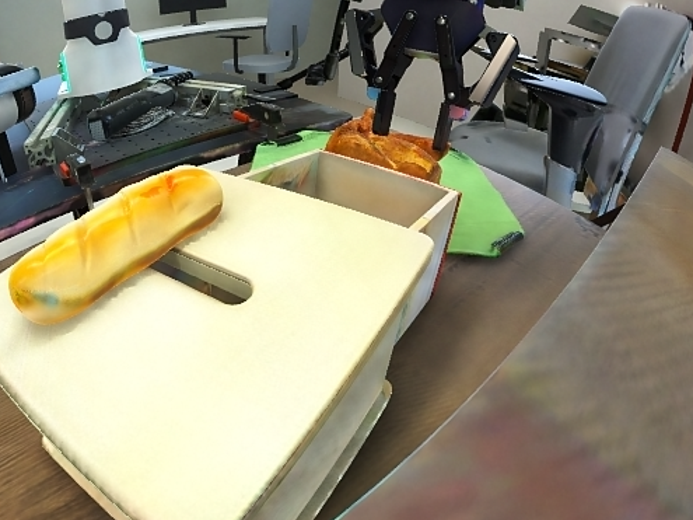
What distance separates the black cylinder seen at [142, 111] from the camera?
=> 22.1 in
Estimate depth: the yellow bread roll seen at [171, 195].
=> 6.1 in
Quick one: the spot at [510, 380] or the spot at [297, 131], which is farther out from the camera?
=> The spot at [297, 131]
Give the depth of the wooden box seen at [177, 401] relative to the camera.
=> 4.0 in
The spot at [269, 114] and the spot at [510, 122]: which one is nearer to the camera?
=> The spot at [269, 114]
